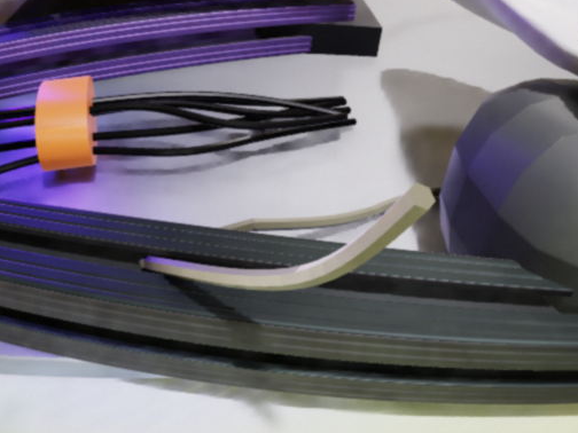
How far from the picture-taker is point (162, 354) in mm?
104

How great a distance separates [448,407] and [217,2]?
0.616ft

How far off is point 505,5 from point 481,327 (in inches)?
3.12

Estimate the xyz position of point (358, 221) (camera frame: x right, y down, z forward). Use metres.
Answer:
(0.020, 0.002, 0.153)

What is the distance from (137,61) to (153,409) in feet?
0.481

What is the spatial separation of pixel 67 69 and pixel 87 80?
53 millimetres

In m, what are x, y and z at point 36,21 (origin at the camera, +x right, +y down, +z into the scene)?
(-0.107, -0.079, 0.194)

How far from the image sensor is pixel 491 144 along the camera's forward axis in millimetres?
114

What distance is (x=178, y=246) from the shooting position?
10.6 centimetres

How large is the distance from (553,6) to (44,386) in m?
0.163

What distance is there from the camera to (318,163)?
17.3 centimetres

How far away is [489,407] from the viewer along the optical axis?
116 mm

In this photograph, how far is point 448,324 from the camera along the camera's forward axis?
0.095m

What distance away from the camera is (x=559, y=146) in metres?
0.101

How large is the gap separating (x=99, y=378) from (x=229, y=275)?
0.056 metres

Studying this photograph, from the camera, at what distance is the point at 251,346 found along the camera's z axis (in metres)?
0.098

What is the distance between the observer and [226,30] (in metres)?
0.215

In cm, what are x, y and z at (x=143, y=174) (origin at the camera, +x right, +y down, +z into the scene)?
(-4.6, -1.3, 16.2)
